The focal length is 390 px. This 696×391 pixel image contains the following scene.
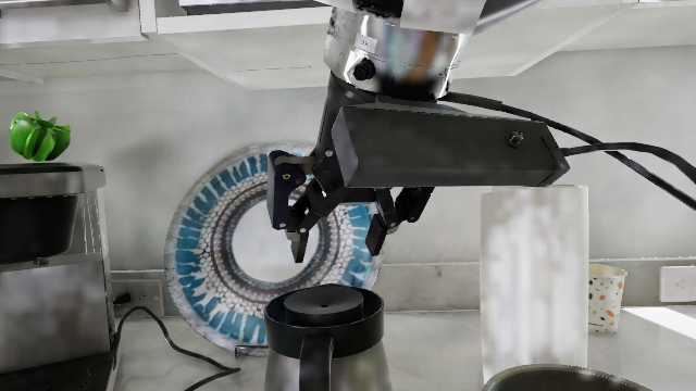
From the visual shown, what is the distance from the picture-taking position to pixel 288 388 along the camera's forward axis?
0.387 metres

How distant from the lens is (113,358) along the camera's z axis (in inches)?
24.26

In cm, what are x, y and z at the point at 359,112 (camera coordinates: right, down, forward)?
(0.6, -4.2, 19.7)

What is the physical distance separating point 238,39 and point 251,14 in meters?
0.052

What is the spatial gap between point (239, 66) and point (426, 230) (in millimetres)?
501

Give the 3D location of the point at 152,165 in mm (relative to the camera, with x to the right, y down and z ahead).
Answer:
(-434, -66, 875)

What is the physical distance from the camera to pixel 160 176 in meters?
0.877

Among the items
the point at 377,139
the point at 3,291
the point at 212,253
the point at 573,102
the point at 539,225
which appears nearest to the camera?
the point at 377,139

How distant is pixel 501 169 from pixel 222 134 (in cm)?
74.9

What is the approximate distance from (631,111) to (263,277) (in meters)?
0.822

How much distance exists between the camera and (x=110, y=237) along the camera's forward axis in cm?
89.4

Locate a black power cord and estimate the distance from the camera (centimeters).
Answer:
(208,379), 54.6 centimeters

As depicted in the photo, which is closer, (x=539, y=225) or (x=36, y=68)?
(x=539, y=225)

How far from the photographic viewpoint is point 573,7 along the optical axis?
0.452 m

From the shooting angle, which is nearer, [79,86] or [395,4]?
[395,4]

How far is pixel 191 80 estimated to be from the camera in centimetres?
85.6

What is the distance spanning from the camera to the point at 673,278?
81.2 centimetres

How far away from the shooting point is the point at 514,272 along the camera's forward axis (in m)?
0.493
